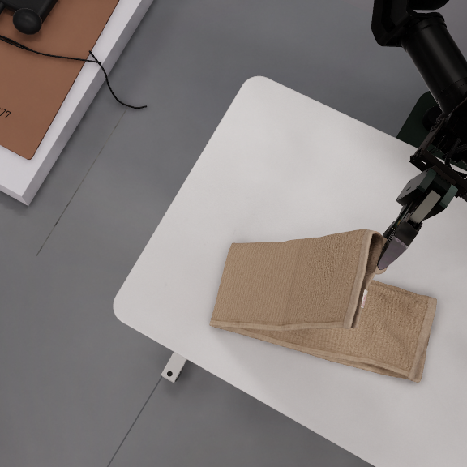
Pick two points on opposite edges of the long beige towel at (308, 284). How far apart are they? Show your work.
Actual size ~ 39.7 cm
Endpoints: (225, 263), (433, 316)
Size in the image = sqrt((433 - 225)**2 + (316 - 263)**2) = 215 px
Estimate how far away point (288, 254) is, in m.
1.444
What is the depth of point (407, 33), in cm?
142.5
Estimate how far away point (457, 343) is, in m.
1.517
